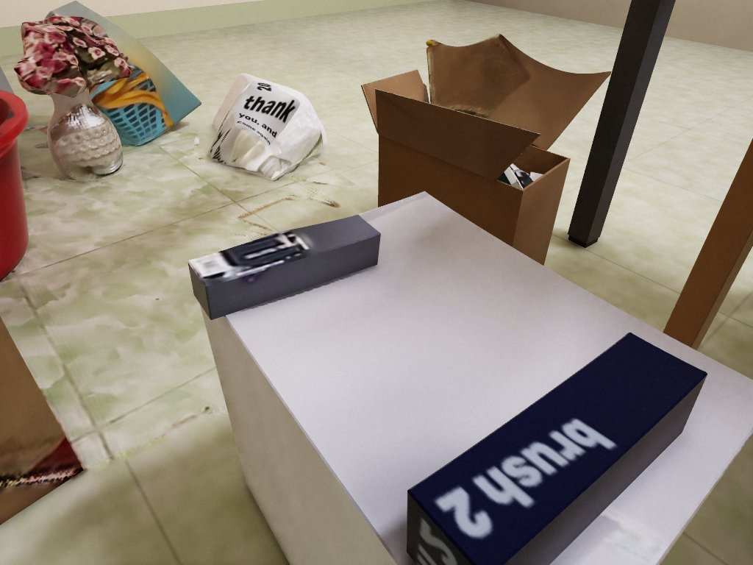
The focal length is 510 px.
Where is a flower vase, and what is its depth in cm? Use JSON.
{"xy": [79, 122], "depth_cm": 109.4}
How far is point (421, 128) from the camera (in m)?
0.704
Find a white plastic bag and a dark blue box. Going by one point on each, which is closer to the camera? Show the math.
White plastic bag: pixel (248, 115), depth ≈ 113.8 cm
Dark blue box: pixel (578, 468), depth ≈ 20.3 cm
Depths: 20.3 < 113.8
Closer: dark blue box
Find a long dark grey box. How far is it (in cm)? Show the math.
Position in the image: (349, 238)
Edges: (193, 292), (380, 233)
Size in the image = √((380 − 193)² + (292 − 233)²) = 196 px
Real size ≈ 13.7 cm
Depth = focal length × real size ÷ size in the image = 510 × 13.7 ÷ 196 = 35.6 cm
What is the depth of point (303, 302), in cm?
35.9
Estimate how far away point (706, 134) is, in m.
1.417
